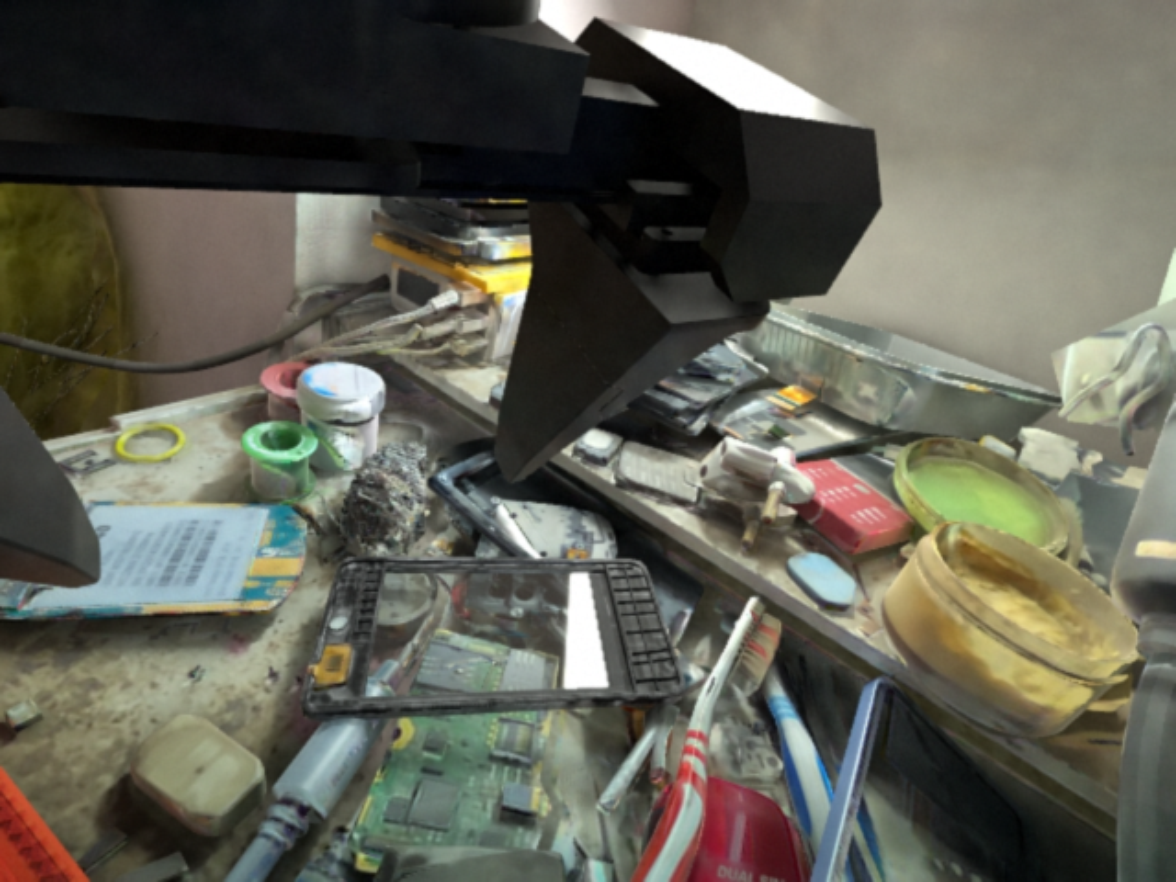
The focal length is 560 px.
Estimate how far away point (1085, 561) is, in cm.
24.7
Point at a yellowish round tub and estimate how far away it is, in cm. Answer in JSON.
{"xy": [1011, 601], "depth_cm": 21.9}
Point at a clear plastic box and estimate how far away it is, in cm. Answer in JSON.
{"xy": [893, 390], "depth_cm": 31.0}
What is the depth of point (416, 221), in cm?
32.0
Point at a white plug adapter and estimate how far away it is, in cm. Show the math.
Position in the image: (774, 482)
Edge pixels: (719, 508), (794, 453)
Span in pixels = √((794 - 719)² + (508 - 453)²) = 93 px
True span ≈ 4.1 cm
Depth = focal length · true span / span in pixels = 560 · 4.1 / 93 = 24.7 cm
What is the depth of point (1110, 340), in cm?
21.7
